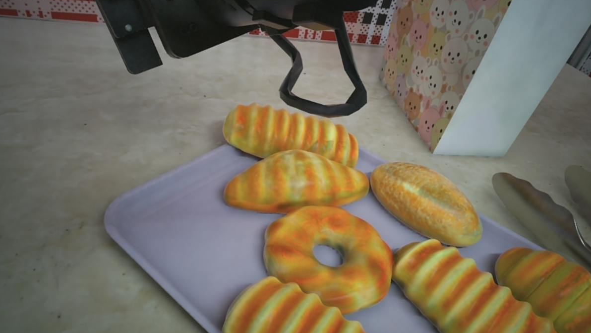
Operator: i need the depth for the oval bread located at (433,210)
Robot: about 14.2 inches
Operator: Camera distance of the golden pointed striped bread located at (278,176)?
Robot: about 14.1 inches
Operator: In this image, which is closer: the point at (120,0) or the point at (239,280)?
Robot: the point at (120,0)
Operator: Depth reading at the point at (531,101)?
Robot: about 18.8 inches
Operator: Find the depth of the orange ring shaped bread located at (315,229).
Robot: about 13.3 inches
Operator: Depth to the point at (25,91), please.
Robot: about 18.2 inches
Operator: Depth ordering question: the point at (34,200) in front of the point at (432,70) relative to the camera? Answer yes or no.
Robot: yes
